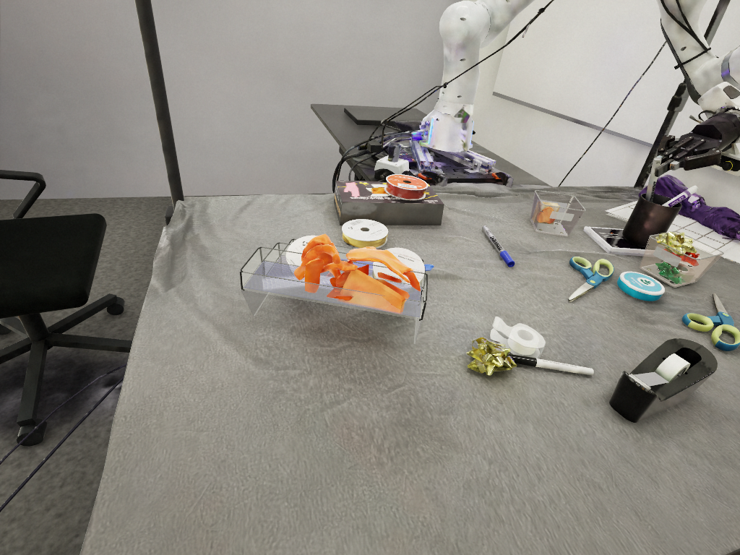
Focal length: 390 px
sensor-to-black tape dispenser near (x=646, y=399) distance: 46.8cm
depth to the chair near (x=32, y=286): 101.3cm
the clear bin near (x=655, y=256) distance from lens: 81.0cm
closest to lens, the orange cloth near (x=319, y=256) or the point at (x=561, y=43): The orange cloth near (x=319, y=256)
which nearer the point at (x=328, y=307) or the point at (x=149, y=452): The point at (x=149, y=452)
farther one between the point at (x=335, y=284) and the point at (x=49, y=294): The point at (x=49, y=294)
